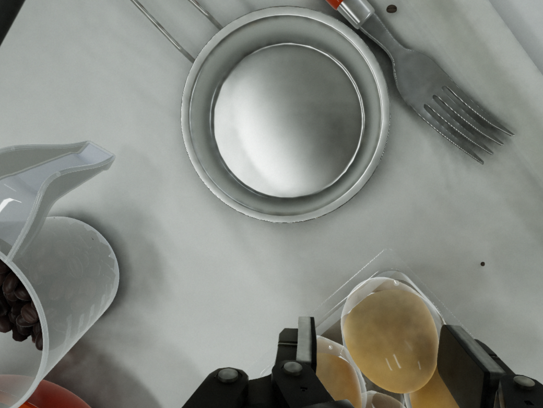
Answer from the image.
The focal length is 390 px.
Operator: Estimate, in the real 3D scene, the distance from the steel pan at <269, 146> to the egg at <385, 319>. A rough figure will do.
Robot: 11 centimeters
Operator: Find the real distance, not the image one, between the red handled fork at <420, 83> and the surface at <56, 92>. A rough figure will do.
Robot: 20 centimeters
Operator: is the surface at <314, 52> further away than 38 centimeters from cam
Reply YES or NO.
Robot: NO
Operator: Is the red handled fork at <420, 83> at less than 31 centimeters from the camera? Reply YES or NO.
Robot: YES
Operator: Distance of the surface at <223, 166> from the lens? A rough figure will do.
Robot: 22 centimeters
